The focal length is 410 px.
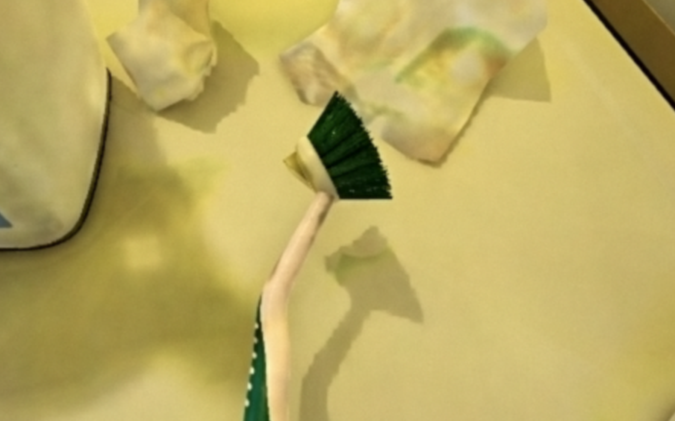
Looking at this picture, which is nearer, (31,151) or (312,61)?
(31,151)

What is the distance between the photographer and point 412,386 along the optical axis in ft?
0.70

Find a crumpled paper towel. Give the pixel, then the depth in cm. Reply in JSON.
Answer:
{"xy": [409, 81], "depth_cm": 31.5}

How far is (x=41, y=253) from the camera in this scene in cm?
21.2

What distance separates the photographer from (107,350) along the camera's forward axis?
19.2cm

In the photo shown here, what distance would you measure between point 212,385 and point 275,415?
0.07 metres

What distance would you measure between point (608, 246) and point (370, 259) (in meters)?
0.15

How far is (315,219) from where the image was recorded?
179mm

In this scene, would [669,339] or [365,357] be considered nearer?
[365,357]

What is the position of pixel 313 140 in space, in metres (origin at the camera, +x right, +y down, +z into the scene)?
(-0.013, -0.030, 0.184)

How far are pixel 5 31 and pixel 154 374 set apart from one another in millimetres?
170

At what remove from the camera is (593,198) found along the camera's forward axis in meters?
0.30

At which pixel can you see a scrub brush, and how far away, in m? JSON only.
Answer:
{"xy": [336, 175], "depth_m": 0.181}

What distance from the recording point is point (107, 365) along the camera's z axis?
188 millimetres

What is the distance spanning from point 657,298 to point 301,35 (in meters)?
0.29

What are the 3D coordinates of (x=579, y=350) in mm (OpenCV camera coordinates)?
(125, 77, 240)

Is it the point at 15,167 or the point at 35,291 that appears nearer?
the point at 15,167

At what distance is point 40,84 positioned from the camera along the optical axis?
17.5 centimetres

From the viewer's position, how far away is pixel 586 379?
232mm
